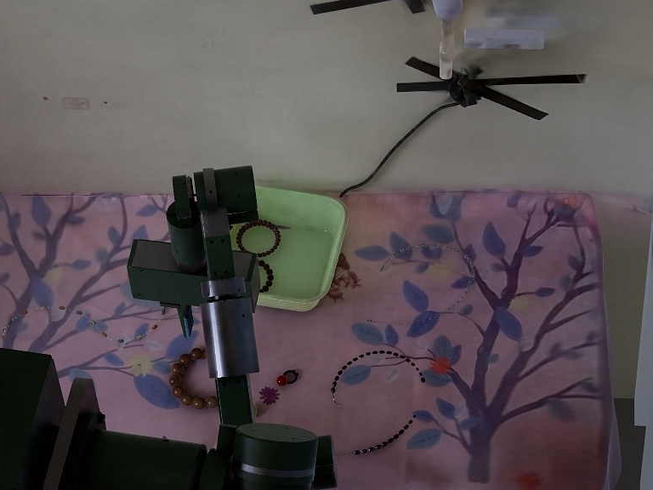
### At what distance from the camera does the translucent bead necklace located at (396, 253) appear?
approx. 11.4 feet

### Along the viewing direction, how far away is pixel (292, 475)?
approx. 8.7 feet

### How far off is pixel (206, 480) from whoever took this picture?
approx. 8.7 feet

